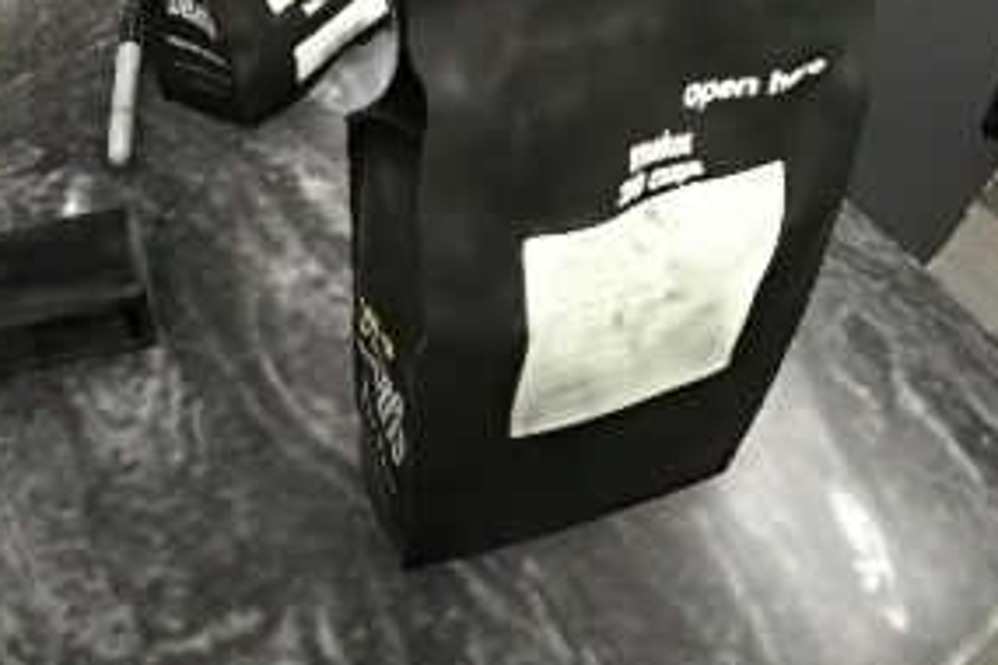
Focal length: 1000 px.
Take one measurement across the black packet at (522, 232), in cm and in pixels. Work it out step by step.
Actual span ~ 12.7 cm
Endpoints: (350, 235), (833, 229)
Span in pixels = sqrt((833 - 350)**2 + (235 - 229)**2) = 483 px
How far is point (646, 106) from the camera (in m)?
0.23
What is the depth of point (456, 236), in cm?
21.0
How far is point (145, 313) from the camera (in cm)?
35.4
